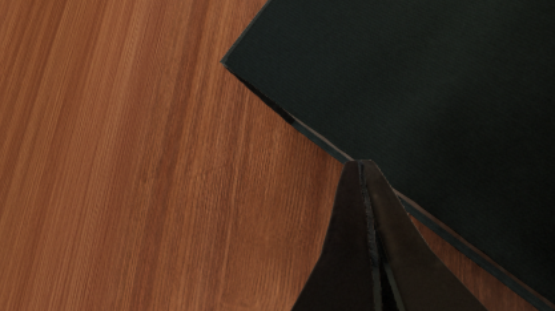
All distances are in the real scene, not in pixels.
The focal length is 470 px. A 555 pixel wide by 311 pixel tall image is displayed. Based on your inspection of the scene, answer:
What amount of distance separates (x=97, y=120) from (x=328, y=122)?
0.217 meters

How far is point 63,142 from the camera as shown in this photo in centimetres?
34.6

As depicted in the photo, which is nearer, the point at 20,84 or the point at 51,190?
the point at 51,190

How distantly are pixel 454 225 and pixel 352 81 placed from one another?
6.5 centimetres

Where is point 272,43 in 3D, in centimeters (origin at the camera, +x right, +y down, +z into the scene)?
(-0.2, -4.7, 19.7)

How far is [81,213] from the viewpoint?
321mm

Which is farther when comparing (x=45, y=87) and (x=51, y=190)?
(x=45, y=87)

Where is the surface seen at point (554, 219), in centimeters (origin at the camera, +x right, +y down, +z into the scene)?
(8.4, 2.0, 13.7)

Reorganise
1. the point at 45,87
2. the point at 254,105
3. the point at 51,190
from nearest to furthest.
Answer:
the point at 254,105, the point at 51,190, the point at 45,87

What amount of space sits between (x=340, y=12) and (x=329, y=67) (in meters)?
0.024

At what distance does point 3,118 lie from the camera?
0.378m

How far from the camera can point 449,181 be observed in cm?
15.3

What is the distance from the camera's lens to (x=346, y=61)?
0.592ft

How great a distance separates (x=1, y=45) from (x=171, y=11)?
16.2cm

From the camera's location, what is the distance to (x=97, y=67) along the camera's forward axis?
0.353 meters

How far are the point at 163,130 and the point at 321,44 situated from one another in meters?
0.159

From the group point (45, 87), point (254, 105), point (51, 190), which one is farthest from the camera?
point (45, 87)

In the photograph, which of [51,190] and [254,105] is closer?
[254,105]

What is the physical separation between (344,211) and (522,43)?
11.1 centimetres

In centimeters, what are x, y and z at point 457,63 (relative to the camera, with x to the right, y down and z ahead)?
(6.4, -3.3, 16.3)

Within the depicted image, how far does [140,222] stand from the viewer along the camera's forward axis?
30.1 centimetres

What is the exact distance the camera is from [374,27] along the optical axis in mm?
180

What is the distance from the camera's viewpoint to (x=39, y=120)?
0.362 metres
